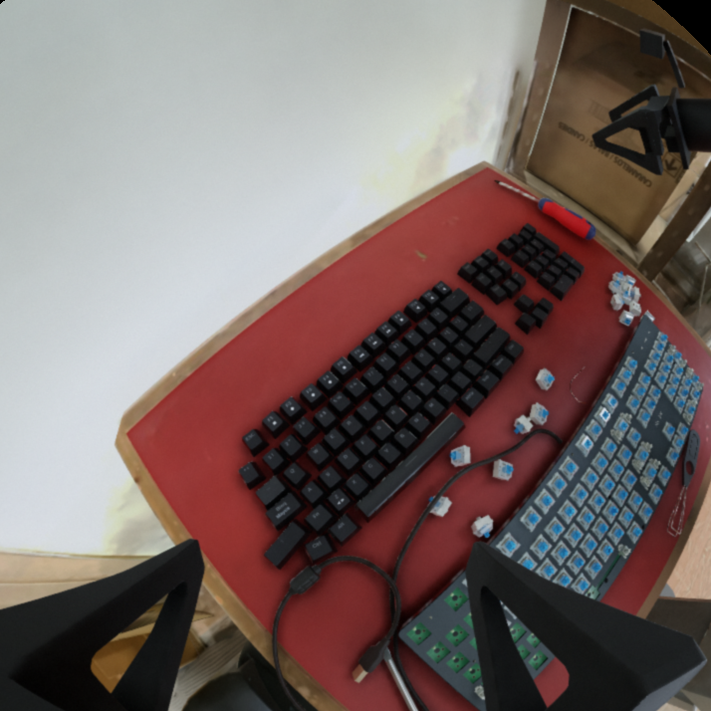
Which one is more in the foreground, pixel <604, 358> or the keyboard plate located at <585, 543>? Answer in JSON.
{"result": "keyboard plate located at <585, 543>"}
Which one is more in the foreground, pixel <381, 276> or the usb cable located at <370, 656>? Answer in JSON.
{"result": "usb cable located at <370, 656>"}
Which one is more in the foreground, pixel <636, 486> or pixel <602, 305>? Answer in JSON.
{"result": "pixel <636, 486>"}
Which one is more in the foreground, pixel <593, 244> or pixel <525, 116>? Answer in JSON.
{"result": "pixel <593, 244>"}
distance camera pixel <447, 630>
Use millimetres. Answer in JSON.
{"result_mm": 201}
